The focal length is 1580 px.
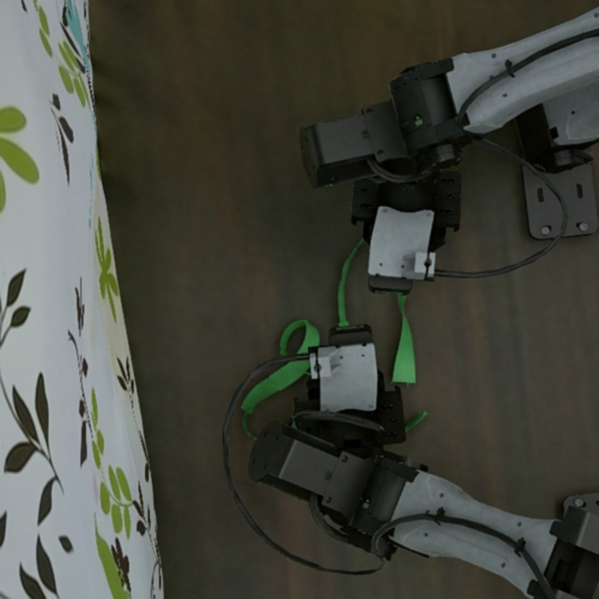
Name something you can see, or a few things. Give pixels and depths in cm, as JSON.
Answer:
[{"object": "green ribbon", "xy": [271, 383], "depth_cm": 159.4}]

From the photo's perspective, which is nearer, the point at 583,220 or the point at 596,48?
the point at 596,48

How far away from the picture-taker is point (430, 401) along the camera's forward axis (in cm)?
160.7

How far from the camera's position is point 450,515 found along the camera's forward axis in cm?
127.0

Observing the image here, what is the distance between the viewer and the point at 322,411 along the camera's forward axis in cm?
141.3

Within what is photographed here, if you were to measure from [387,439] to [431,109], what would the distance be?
1.137 ft

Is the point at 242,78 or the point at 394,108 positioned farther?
the point at 242,78

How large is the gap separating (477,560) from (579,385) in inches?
16.37

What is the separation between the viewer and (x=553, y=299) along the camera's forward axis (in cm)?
161.9

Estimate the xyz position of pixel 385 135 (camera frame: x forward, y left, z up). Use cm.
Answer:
(137.9, -7.5, 14.3)

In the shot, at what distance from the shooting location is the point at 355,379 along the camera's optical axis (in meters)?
1.448

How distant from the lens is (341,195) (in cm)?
163.5

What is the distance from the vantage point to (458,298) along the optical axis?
162.0 cm

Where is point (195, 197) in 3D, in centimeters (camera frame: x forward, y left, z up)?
(163.7, 10.8, 10.6)

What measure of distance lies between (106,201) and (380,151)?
0.378 m

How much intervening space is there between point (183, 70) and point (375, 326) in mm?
334

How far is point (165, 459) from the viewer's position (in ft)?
5.262

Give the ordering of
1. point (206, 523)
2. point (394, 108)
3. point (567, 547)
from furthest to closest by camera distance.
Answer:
point (206, 523), point (394, 108), point (567, 547)
